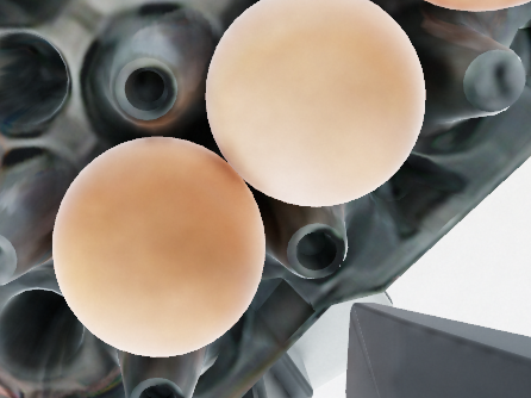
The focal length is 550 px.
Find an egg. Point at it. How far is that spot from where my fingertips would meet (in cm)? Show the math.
Where the fingertips would meet: at (160, 351), depth ≈ 7.0 cm
Egg: at (301, 98), depth ≈ 7.7 cm
Ahead = object depth - fingertip depth = 7.7 - 7.0 = 0.7 cm
Right of the fingertips ≈ 1.9 cm
Down from the fingertips ≈ -3.3 cm
Distance = sqrt(ahead^2 + right^2 + down^2) = sqrt(0.7^2 + 1.9^2 + (-3.3)^2) = 3.9 cm
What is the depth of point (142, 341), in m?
0.08
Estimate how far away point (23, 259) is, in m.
0.11
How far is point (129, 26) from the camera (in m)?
0.12
